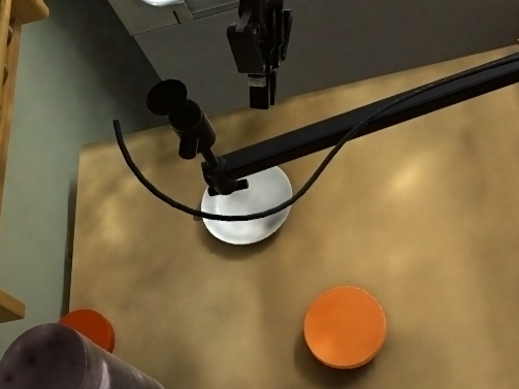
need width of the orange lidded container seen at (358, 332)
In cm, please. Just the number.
7.8
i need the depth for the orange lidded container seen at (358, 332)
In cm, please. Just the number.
65.6
